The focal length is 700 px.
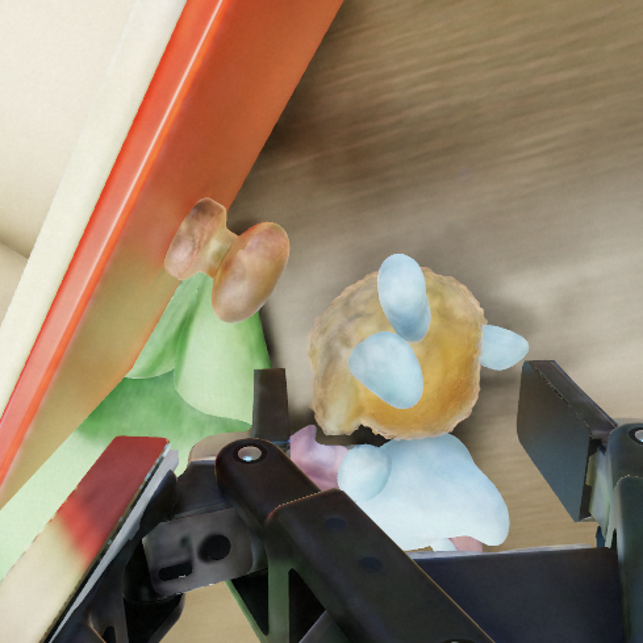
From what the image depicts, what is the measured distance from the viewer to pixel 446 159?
0.590 feet

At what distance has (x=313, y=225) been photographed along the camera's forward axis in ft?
0.634

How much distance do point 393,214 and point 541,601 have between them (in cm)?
11.6

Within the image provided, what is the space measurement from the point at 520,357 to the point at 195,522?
0.100m

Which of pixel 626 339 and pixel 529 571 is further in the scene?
pixel 626 339

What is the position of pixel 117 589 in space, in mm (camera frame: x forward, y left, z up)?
(98, 28, -37)

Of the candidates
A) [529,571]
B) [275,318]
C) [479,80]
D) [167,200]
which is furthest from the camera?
[275,318]

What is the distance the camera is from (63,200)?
10.2 centimetres

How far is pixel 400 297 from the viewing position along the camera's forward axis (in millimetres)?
145

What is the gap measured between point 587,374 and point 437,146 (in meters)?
0.074

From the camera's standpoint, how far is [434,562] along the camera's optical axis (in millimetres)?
100

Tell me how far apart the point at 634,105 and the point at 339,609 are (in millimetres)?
138

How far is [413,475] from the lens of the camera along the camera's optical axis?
17.6 cm

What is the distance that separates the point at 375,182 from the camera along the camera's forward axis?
0.186 metres

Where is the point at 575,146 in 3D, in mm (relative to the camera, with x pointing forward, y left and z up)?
(172, -62, 43)

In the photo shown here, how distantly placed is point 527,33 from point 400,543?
0.133m

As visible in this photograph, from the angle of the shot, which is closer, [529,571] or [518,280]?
[529,571]

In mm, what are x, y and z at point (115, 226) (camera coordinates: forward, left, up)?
(102, 30, 14)

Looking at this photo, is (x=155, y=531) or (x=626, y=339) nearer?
(x=155, y=531)

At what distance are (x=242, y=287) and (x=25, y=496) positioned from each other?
0.125 metres

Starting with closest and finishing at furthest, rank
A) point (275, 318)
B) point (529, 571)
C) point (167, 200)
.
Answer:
point (529, 571), point (167, 200), point (275, 318)

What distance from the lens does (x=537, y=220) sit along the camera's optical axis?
0.591ft

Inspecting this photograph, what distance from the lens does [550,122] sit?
0.172 metres
